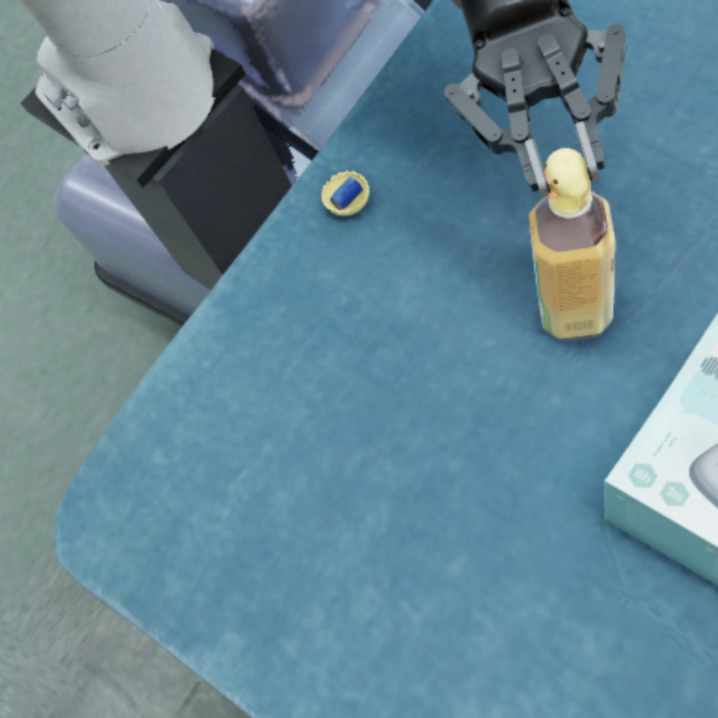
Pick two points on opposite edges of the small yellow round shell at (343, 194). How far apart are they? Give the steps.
Real size: about 4.7 cm
Edge pixels: (324, 204), (367, 182)
Size in pixels = sqrt((367 - 324)^2 + (204 - 182)^2) = 48 px
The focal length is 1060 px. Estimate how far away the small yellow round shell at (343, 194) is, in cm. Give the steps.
Distance = focal length * real size / size in pixels = 1060 * 4.7 / 48 = 103.8 cm
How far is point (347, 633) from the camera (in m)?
0.871
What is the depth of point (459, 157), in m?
1.034
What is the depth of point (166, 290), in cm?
164.3
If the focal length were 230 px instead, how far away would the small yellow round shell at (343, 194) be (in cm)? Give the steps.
Distance = focal length * real size / size in pixels = 230 * 4.7 / 48 = 22.5 cm
